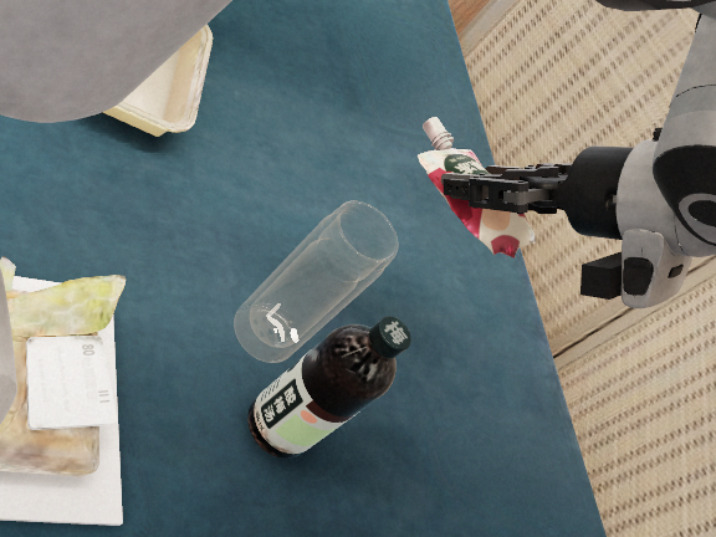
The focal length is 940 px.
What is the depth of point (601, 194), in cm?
73.4
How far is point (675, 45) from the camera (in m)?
1.211
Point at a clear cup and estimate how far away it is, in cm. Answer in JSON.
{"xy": [267, 328], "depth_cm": 84.6}
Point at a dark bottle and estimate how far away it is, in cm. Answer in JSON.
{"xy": [300, 395], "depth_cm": 76.9}
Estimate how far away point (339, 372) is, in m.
0.731
